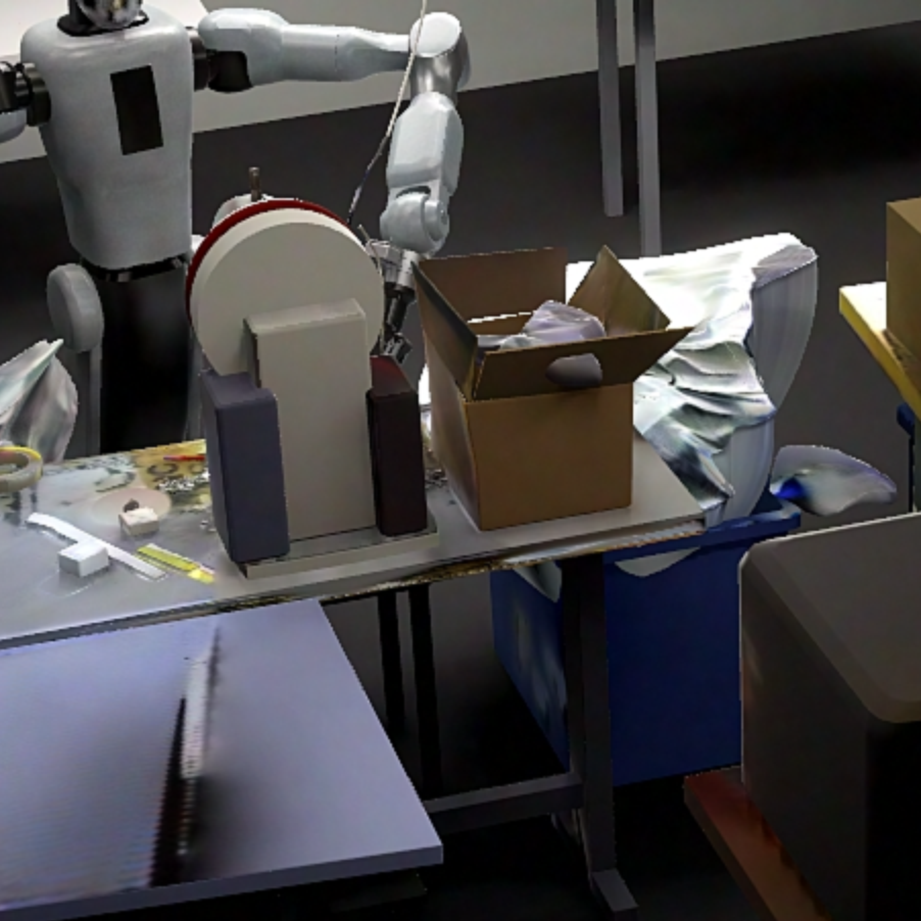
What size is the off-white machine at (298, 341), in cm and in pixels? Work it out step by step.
True size ≈ 50.0 cm
Opposite edges: (280, 210), (331, 567)
Size in the image = √((331 - 280)² + (567 - 210)²) = 361 px
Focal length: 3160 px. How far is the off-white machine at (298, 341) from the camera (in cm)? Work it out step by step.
Depth = focal length · true size / size in the image = 3160 · 50.0 / 361 = 437.7 cm
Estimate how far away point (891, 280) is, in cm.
488.3
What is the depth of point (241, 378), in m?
4.323
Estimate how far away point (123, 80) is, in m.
4.930
